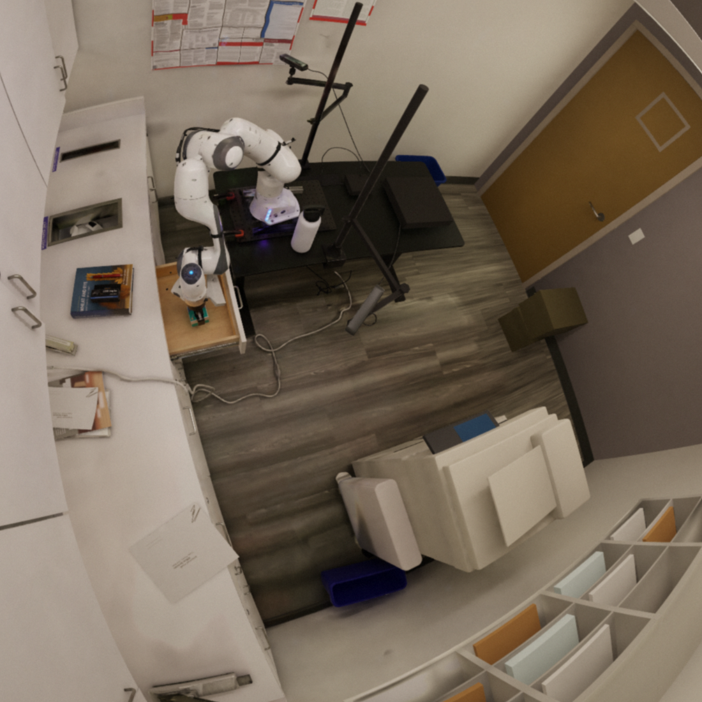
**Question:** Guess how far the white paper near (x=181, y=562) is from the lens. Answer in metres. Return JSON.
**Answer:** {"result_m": 1.063}

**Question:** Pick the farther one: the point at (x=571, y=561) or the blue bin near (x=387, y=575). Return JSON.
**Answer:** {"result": "blue bin near (x=387, y=575)"}

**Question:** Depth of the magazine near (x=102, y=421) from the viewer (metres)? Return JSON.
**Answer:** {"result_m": 1.096}

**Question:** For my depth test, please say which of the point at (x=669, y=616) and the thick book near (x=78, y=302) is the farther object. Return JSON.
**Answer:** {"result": "thick book near (x=78, y=302)"}

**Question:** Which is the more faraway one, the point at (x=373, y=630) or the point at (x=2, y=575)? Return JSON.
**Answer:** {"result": "point at (x=373, y=630)"}

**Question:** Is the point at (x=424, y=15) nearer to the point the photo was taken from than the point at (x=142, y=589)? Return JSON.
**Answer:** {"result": false}

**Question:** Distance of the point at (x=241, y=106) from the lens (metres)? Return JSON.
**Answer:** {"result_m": 1.766}

